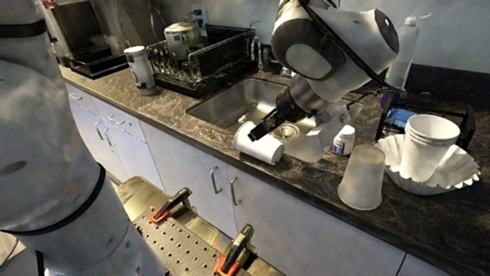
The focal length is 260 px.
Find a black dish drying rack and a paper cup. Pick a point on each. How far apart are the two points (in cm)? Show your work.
Black dish drying rack: pixel (224, 54), depth: about 104.4 cm
Paper cup: pixel (356, 183), depth: about 50.0 cm
Difference in the image plane: about 51.9 cm
Depth difference = 104.4 - 50.0 = 54.4 cm
Total distance = sqrt(difference in the image plane^2 + depth difference^2) = sqrt(51.9^2 + 54.4^2) = 75.2 cm
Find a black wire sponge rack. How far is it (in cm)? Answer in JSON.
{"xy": [470, 128], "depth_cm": 55.9}
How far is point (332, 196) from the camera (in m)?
0.55
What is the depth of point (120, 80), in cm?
124.9
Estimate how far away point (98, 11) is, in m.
1.40
